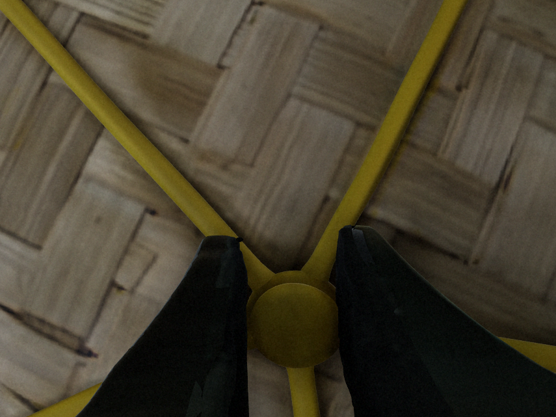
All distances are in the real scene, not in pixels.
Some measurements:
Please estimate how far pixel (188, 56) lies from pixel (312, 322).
55 mm
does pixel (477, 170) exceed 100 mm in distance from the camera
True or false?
True
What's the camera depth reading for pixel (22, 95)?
138 mm
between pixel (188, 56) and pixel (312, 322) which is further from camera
Pixel (188, 56)
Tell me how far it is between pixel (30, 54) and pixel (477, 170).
87 mm
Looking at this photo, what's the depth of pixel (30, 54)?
138 mm
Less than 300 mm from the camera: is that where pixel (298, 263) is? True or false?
True
